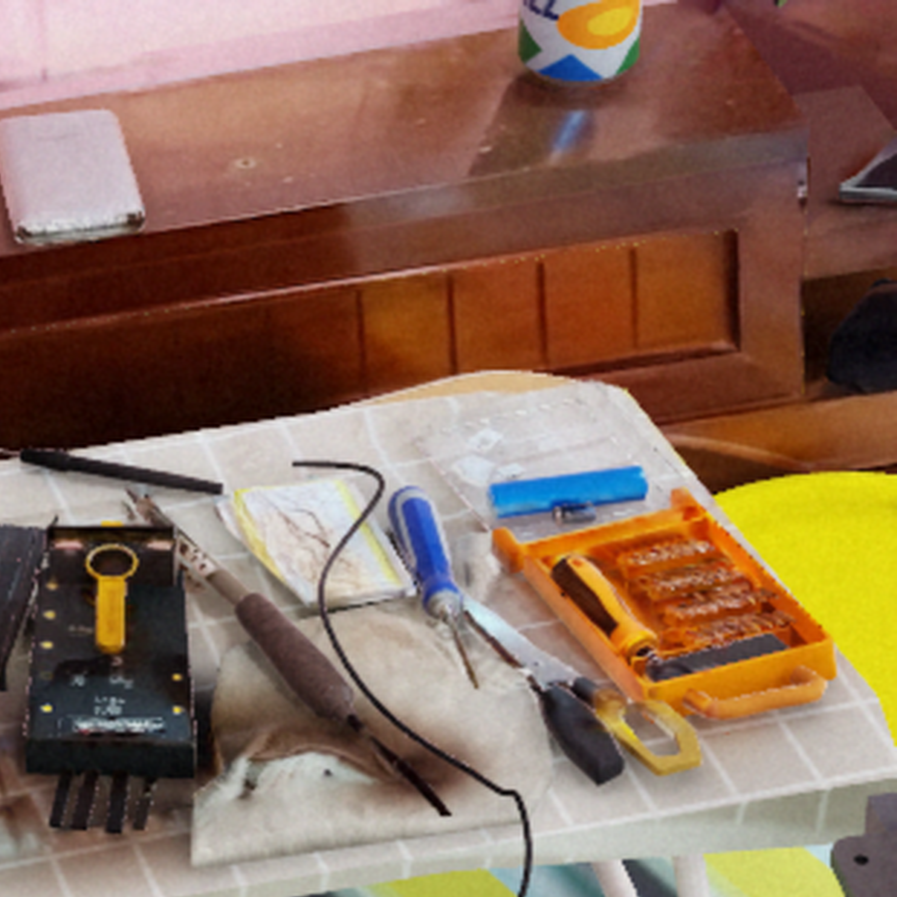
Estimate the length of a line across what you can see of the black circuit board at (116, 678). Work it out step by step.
Real size ≈ 7.1 cm
Opposite edges: (28, 678), (190, 678)
Size in pixels = 190 - 28 = 162 px
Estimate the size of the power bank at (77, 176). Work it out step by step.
Real size ≈ 6.5 cm
Opposite edges: (3, 183), (132, 171)
Size in pixels = √((132 - 3)² + (183 - 171)²) = 130 px
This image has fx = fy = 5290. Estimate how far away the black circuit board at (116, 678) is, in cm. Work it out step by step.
Depth = focal length × real size / size in pixels = 5290 × 7.1 / 162 = 231.8 cm
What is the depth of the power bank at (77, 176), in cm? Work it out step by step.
Depth = focal length × real size / size in pixels = 5290 × 6.5 / 130 = 264.5 cm
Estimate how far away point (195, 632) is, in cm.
238.4
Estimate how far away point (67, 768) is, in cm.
229.8
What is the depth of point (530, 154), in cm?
269.1
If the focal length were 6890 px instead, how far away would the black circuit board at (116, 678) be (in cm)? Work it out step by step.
Depth = focal length × real size / size in pixels = 6890 × 7.1 / 162 = 302.0 cm
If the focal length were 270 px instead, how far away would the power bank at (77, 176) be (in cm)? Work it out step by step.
Depth = focal length × real size / size in pixels = 270 × 6.5 / 130 = 13.5 cm
